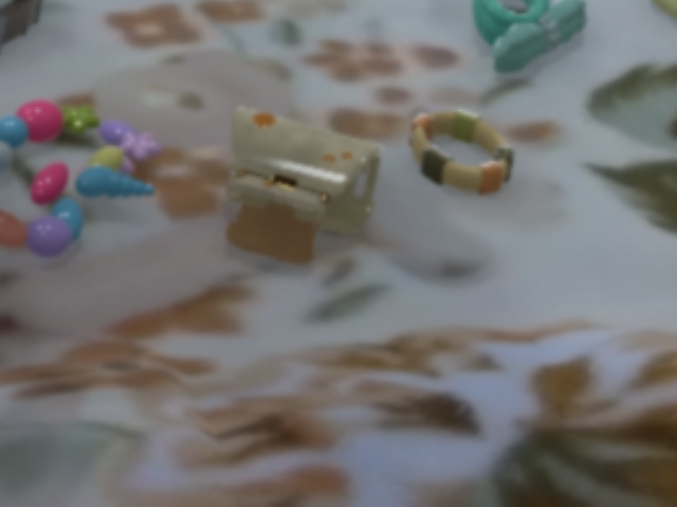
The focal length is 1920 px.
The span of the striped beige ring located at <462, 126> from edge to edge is three centimetres.
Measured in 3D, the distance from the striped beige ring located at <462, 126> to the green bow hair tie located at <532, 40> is five centimetres.
